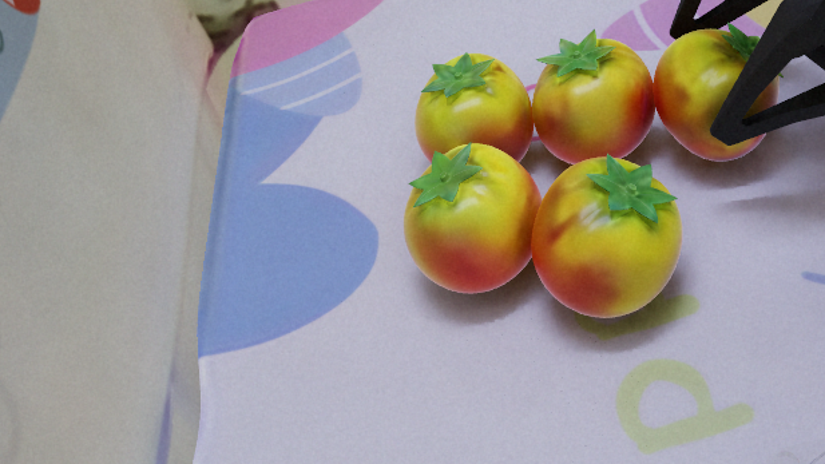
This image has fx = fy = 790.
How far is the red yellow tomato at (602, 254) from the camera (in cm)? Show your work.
Actual span ≈ 7.3 cm
Edges: (588, 315), (626, 160)
Span in the image = √((626 - 588)² + (315 - 160)²) = 160 px
Distance from the camera = focal length · actual span / span in the image = 790 · 7.3 / 160 = 36.0 cm
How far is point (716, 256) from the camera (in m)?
0.39
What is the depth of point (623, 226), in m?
0.33
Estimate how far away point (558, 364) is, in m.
0.36
